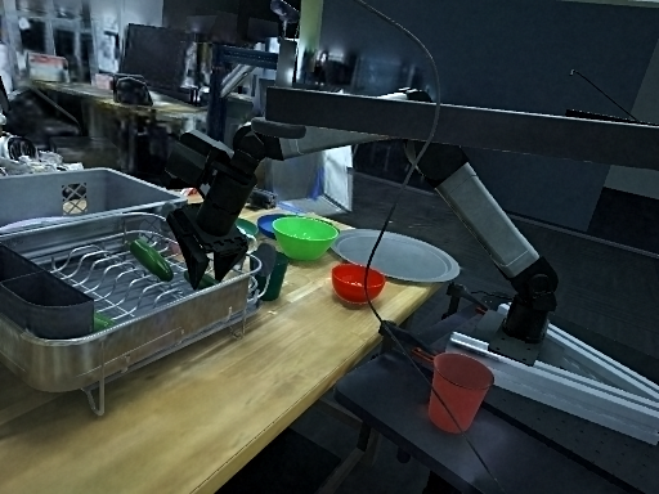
the thick green vegetable @ (x=139, y=245) vs the green bowl @ (x=304, y=245) farther: the green bowl
farther from viewpoint the grey dish rack @ (x=131, y=290) vs the spot at pixel (x=22, y=202): the spot at pixel (x=22, y=202)
the cutlery caddy @ (x=25, y=287) depth estimate: 54 cm
camera-to-spot at pixel (x=50, y=344) distance: 49 cm
the spot at pixel (x=84, y=332) depth from viewpoint: 51 cm
